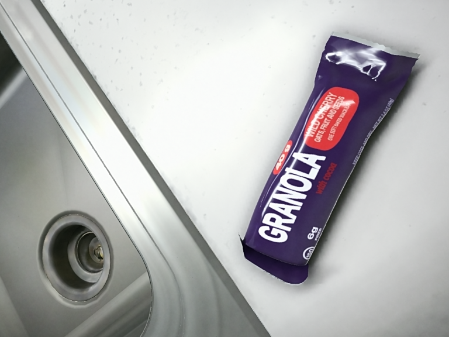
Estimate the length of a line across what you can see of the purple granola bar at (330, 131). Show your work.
Real size ≈ 14.4 cm
Endpoints: (260, 269), (376, 42)
Size in the image = sqrt((376 - 260)^2 + (269 - 42)^2) = 255 px
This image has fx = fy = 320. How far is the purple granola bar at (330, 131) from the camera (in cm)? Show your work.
Depth = focal length * real size / size in the image = 320 * 14.4 / 255 = 18.1 cm
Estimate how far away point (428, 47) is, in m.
0.179
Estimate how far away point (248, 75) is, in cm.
21.4
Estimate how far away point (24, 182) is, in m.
0.453
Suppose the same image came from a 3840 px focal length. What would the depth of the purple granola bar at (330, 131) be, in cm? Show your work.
Depth = focal length * real size / size in the image = 3840 * 14.4 / 255 = 216.8 cm
